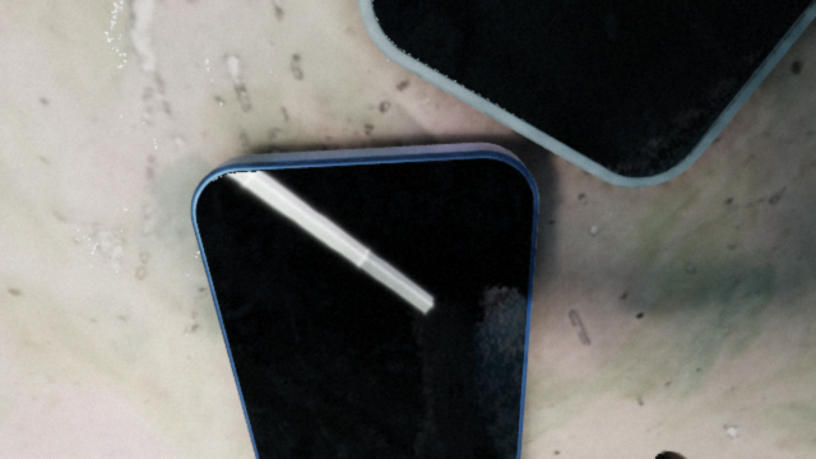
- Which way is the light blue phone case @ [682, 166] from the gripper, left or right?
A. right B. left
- A.
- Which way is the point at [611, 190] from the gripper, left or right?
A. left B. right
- B.
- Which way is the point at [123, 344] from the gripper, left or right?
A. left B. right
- A.
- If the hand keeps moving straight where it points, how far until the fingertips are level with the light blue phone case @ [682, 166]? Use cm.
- 2.7 centimeters
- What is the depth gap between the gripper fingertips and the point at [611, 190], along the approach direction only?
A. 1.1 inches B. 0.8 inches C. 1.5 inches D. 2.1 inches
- C.
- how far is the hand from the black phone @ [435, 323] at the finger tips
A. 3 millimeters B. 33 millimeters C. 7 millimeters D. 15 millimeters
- B.
